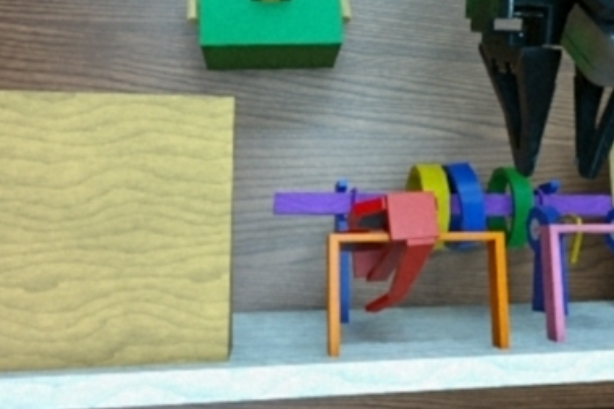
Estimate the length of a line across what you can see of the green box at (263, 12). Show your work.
Actual span: about 12.8 cm
Edges: (187, 12), (350, 12)
Apparent span = 350 - 187 = 163 px
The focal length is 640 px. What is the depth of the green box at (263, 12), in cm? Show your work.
Depth = focal length * actual span / apparent span = 640 * 12.8 / 163 = 50.3 cm
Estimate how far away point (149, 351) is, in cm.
25.6
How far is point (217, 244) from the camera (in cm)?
26.8
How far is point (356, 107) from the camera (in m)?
0.569
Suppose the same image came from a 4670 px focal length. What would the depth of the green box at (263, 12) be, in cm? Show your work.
Depth = focal length * actual span / apparent span = 4670 * 12.8 / 163 = 366.7 cm
